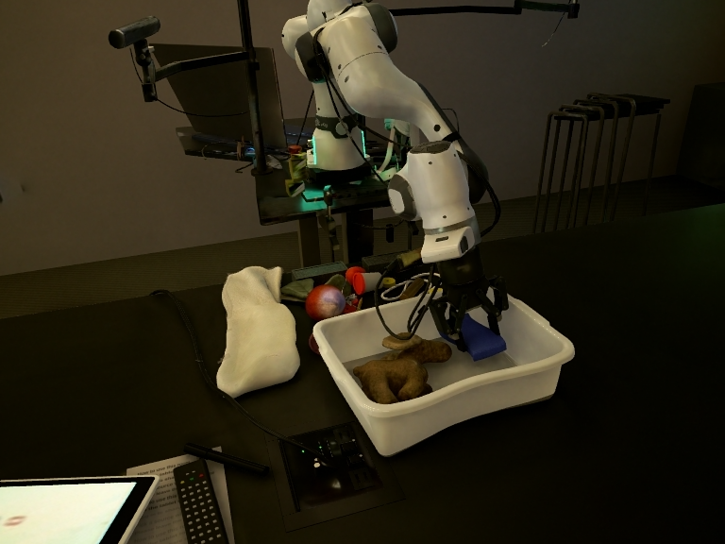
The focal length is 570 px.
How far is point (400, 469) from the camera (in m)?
0.808
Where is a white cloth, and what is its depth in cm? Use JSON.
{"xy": [271, 363], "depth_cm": 97.4}
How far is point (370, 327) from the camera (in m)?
1.015
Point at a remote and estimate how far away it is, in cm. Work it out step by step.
Position in the image: (193, 501)
Endpoints: (181, 510), (217, 500)
Size in pixels = √((217 - 181)² + (510 - 500)²) = 37 px
Actual size ≈ 4.6 cm
Distance = focal length · actual size / size in pixels = 570 · 4.6 / 37 = 70.9 cm
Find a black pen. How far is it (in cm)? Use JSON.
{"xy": [259, 467], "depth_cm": 79.9}
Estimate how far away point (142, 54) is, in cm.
107.8
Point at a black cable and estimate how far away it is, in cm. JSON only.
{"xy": [230, 399], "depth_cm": 89.7}
